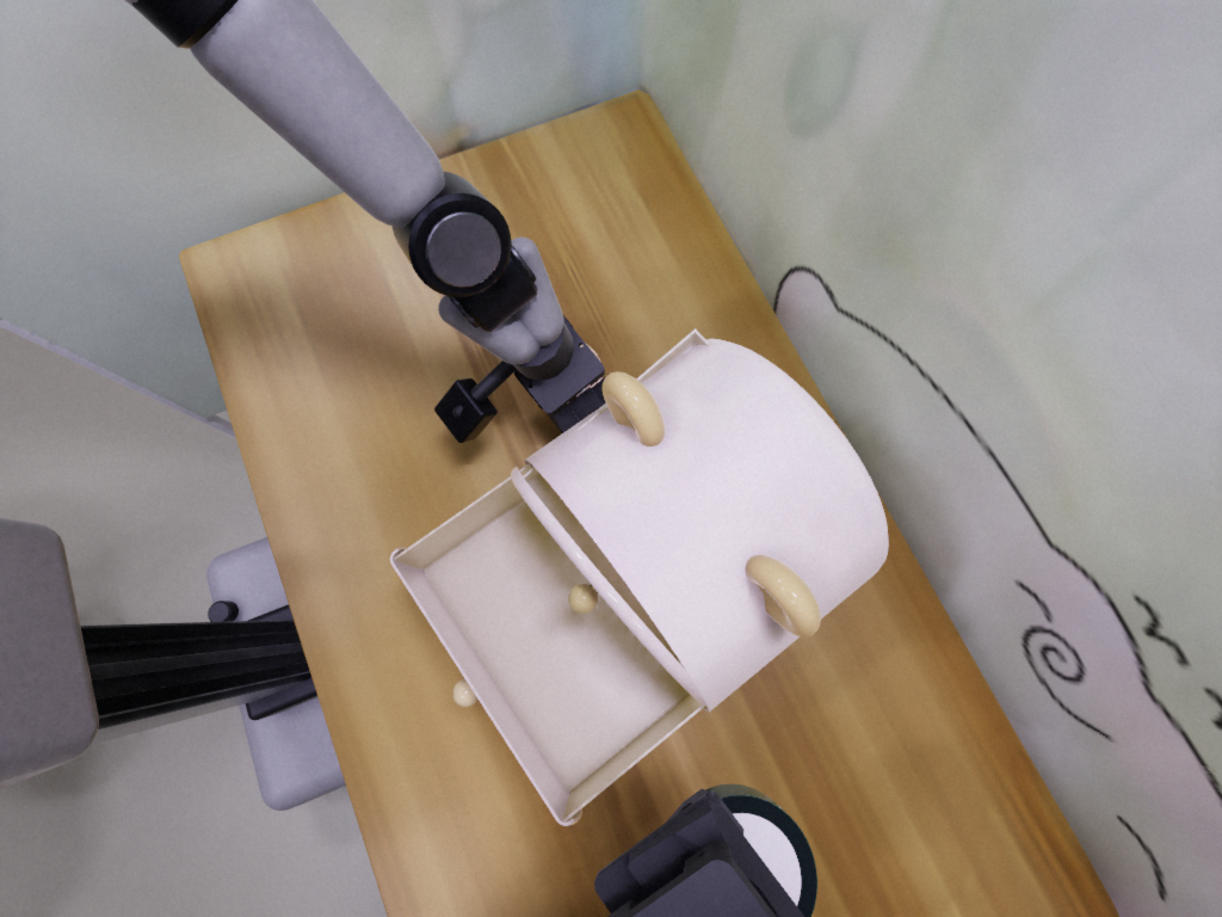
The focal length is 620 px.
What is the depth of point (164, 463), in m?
1.378
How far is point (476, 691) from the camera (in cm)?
41.7
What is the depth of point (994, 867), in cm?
55.4
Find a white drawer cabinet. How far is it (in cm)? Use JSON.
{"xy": [525, 603], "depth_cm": 50.8}
